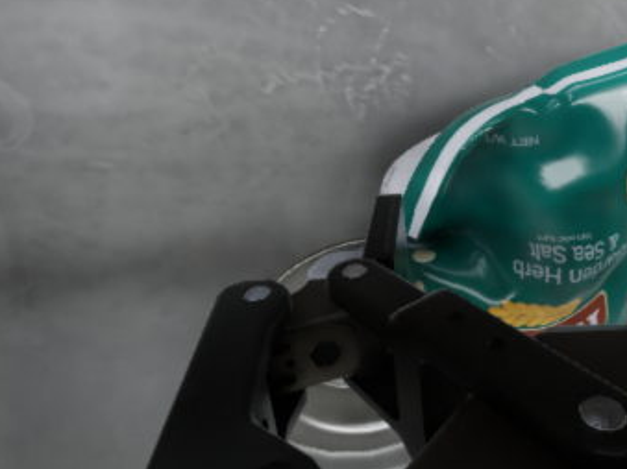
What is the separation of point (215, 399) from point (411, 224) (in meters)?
0.092

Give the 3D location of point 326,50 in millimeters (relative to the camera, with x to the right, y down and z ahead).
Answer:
(5, -65, 201)

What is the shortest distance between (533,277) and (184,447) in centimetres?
14.1

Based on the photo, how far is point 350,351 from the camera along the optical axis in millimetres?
115

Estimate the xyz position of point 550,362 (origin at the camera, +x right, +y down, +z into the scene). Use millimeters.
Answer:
(33, 18, 76)

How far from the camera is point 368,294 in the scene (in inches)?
4.18

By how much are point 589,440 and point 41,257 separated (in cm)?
20.3

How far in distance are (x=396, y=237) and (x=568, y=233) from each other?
79 millimetres

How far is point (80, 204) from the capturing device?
0.217m

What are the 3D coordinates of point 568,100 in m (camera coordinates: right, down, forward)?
(0.079, -0.042, 0.165)

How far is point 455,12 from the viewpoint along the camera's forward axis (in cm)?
19.6

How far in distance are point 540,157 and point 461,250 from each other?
0.154 ft

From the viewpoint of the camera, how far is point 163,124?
20.9cm

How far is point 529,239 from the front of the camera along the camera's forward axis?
18.3 cm

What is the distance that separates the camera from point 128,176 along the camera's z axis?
215 millimetres

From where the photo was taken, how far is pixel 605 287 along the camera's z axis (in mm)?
205

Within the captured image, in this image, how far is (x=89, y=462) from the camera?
0.263m

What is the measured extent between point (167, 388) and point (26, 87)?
0.416 feet
